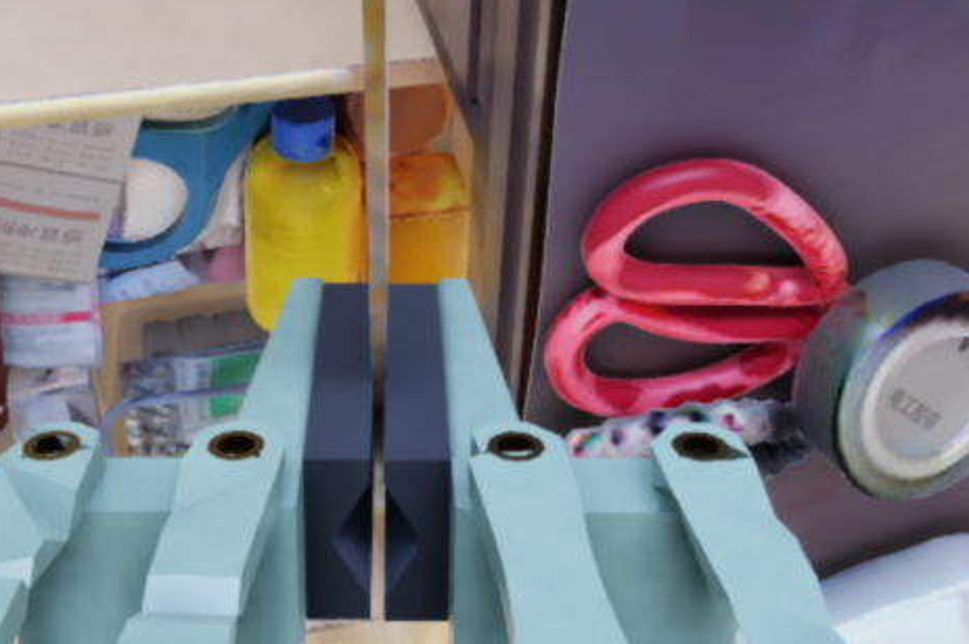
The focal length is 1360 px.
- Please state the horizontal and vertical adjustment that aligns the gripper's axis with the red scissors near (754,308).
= right: 0.101 m and down: 0.066 m
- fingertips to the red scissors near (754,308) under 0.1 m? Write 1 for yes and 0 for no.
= 0
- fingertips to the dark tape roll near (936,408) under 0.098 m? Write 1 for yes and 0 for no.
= 0
